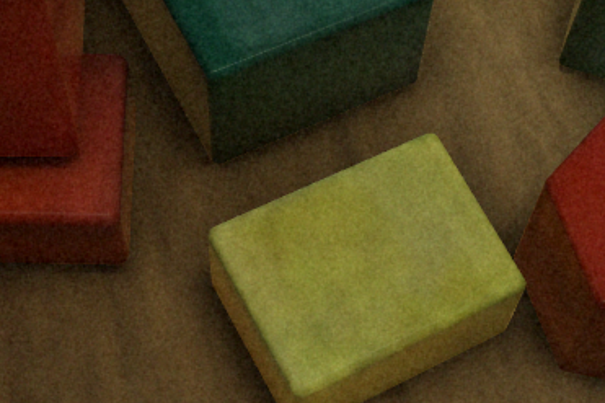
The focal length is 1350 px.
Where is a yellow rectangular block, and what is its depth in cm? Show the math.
Location: (307, 307)
Edge pixels: (241, 337), (485, 215)
Span in pixels = √((485 - 241)² + (337 - 215)²) = 273 px
Real span ≈ 4.0 cm
Distance from the camera = focal length × real span / span in pixels = 1350 × 4.0 / 273 = 19.8 cm
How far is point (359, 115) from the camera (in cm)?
22.3
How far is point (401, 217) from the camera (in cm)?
19.5
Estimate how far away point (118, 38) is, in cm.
22.1
